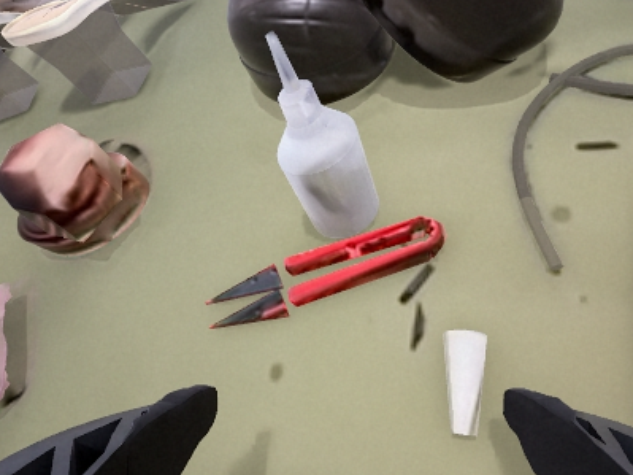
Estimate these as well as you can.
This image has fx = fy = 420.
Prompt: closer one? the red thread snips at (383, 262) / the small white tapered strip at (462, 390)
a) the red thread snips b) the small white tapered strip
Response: b)

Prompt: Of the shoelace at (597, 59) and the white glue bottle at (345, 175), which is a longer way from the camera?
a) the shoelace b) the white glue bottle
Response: a)

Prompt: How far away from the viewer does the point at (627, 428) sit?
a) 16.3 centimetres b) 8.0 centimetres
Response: b)

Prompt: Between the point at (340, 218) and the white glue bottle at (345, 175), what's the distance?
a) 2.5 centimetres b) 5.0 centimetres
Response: a)

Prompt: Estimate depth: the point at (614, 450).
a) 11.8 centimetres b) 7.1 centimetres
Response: b)

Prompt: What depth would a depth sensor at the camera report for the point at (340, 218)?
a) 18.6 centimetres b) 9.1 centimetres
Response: a)

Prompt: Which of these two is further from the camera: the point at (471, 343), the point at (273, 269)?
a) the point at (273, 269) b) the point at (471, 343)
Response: a)

